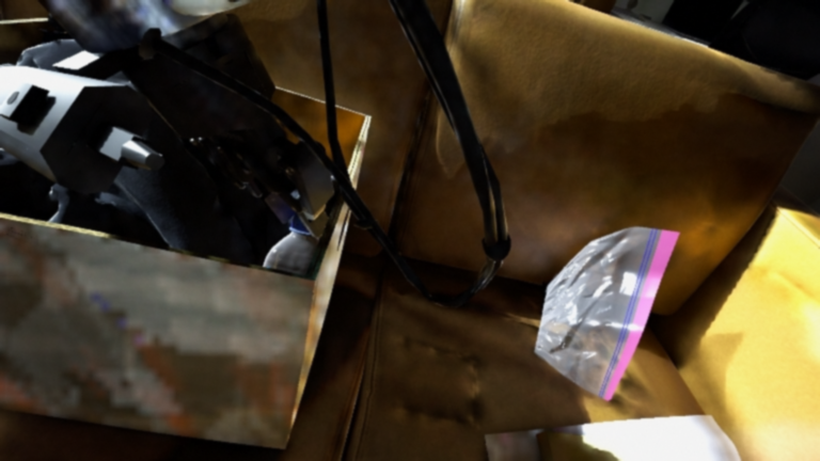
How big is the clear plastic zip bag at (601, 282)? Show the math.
Physical span ≈ 24.1 cm
Edge pixels: (566, 377), (621, 230)
Apparent span = √((621 − 566)² + (377 − 230)²) = 157 px
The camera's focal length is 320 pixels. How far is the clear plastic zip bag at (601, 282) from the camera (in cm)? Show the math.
Depth = focal length × physical span ÷ apparent span = 320 × 24.1 ÷ 157 = 49.1 cm
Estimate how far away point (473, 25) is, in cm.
42.2
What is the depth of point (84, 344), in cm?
22.9
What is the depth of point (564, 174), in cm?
48.1
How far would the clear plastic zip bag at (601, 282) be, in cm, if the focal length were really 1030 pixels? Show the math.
Depth = focal length × physical span ÷ apparent span = 1030 × 24.1 ÷ 157 = 158.1 cm
